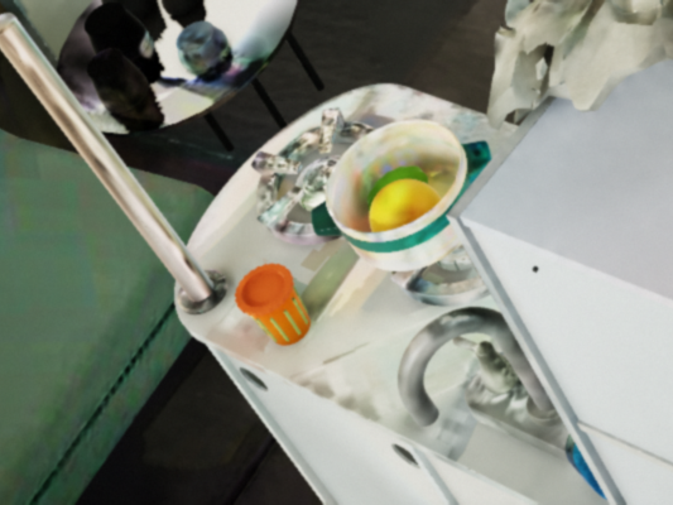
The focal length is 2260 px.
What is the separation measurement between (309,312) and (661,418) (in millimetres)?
543

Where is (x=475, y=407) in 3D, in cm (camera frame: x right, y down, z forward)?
(10.8, 12.0, 175.3)

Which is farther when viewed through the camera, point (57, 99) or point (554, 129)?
point (57, 99)

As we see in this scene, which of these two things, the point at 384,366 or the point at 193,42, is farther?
the point at 193,42

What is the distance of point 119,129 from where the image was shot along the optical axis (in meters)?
3.563

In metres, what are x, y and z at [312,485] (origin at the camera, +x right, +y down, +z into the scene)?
(-0.023, 0.219, 2.123)

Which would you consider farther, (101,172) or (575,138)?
(101,172)

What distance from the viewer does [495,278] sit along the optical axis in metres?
1.415

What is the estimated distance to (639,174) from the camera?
133.3cm

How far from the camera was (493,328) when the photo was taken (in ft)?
5.359

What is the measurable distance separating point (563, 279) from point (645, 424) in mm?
151

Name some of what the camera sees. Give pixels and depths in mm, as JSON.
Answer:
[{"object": "orange container", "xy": [288, 331], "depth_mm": 1884}]

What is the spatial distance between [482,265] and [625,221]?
120 mm

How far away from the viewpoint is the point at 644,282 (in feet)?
4.198

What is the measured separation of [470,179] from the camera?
183.4cm

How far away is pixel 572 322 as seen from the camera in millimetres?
1394

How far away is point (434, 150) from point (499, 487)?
321mm

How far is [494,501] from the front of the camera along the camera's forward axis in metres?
1.802
